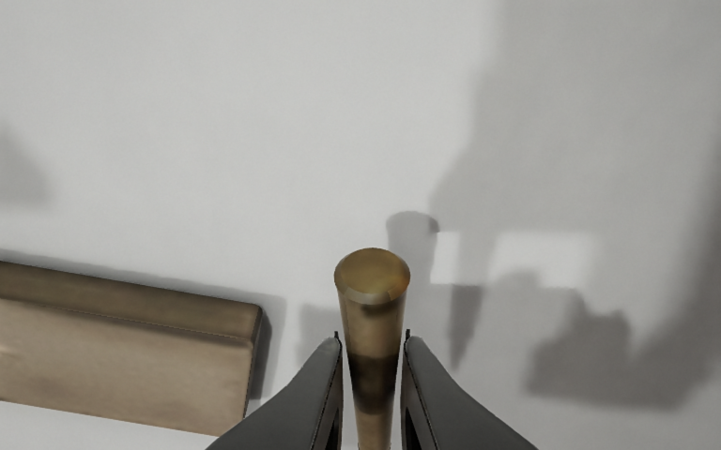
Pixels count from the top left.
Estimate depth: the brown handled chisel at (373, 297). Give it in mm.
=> About 134 mm.
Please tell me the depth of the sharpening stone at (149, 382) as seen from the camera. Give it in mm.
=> Roughly 229 mm.
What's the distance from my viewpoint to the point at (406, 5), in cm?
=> Around 16.6 cm.
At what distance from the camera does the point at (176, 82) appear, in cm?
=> About 18.2 cm from the camera.
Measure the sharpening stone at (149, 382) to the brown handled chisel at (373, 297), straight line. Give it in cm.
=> Around 12.5 cm, point to point.
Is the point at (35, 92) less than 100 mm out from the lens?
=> No.
